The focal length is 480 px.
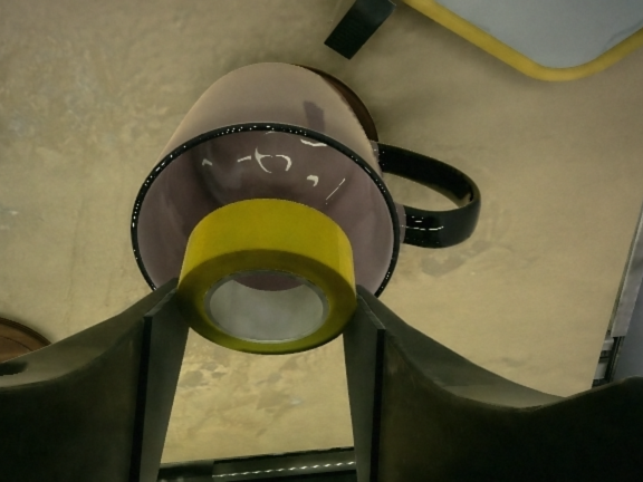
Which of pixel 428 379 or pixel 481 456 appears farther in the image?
pixel 428 379

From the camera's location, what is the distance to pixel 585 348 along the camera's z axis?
331mm

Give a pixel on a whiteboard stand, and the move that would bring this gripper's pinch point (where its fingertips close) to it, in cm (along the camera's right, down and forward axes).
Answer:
(358, 22), offset (2.9, -9.0, 3.8)

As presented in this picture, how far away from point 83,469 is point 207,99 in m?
0.13

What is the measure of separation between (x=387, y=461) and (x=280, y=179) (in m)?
0.16

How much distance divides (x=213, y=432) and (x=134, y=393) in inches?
11.52

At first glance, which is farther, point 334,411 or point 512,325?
point 334,411

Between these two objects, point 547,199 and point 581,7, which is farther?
point 547,199

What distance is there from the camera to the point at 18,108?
8.70 inches

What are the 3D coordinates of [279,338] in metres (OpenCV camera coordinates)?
(-0.012, 0.028, 0.137)

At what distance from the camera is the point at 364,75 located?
0.22m

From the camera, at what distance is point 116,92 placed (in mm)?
219

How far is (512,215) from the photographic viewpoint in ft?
0.88

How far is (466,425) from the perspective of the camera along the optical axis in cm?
6.3

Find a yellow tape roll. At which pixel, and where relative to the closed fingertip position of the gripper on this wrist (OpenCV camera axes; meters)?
(230, 320), offset (-0.010, 0.013, -0.006)

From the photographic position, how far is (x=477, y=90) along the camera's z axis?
9.03 inches

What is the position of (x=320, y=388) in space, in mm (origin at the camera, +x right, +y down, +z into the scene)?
(-1, 105, 343)

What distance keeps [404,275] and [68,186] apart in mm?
192

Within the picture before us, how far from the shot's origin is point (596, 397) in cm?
3.9
